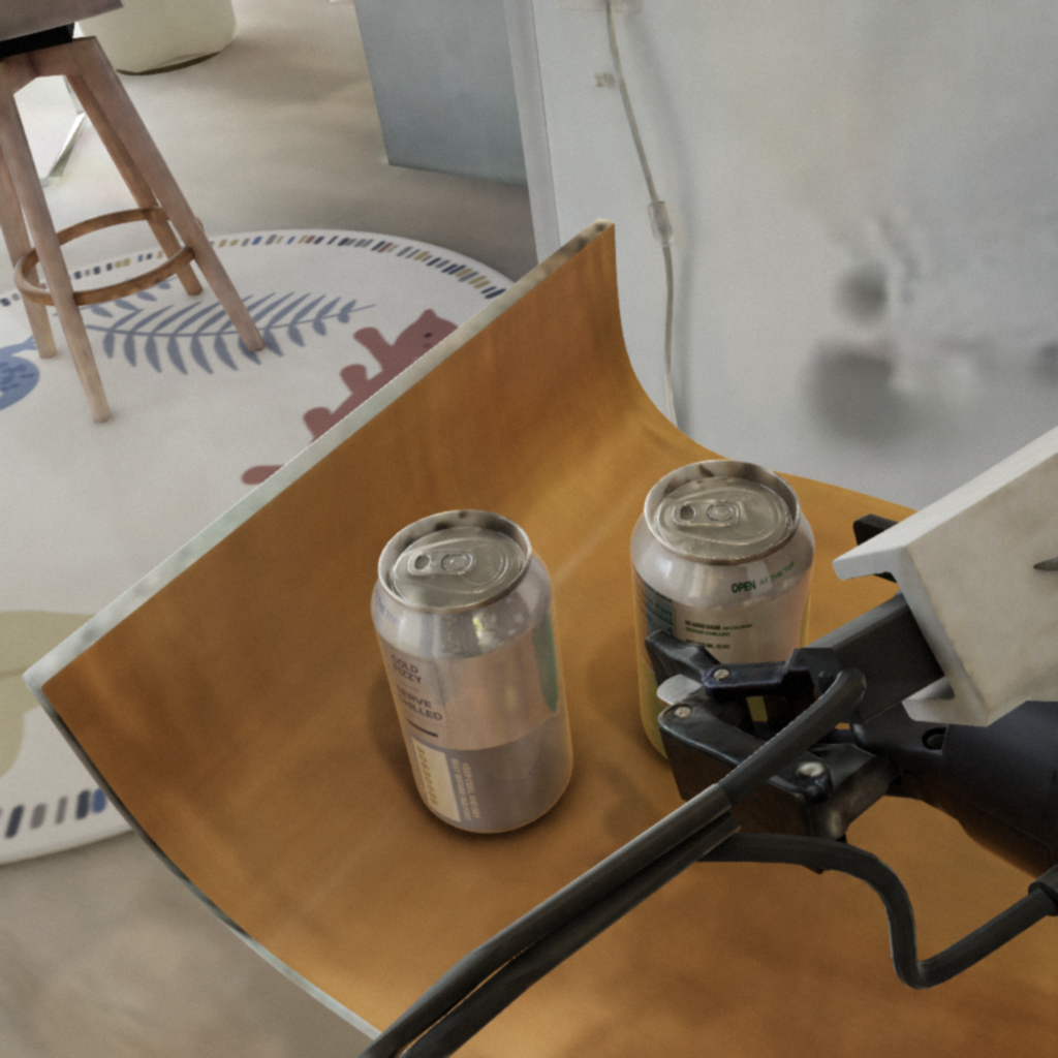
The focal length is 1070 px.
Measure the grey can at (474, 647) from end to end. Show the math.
Physical span ≈ 12.7 cm
Edges: (440, 512), (519, 827)
Span in the image = sqrt((519 - 440)^2 + (827 - 512)^2) = 325 px
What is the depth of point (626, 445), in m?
0.58
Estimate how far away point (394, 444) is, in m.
0.45
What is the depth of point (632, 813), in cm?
42.7
